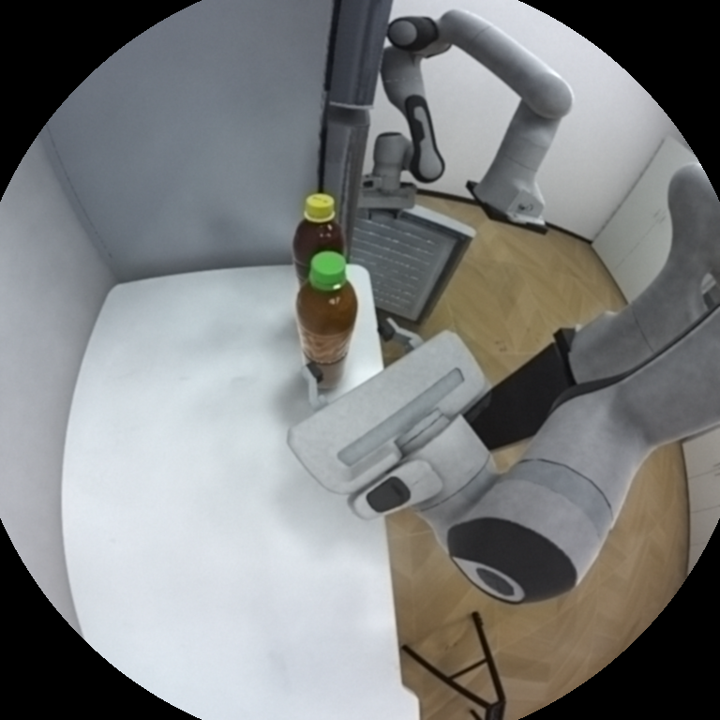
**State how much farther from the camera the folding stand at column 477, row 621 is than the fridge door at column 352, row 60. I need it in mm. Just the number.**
506

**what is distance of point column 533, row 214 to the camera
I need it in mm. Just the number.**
546

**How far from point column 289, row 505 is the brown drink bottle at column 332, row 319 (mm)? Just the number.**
247

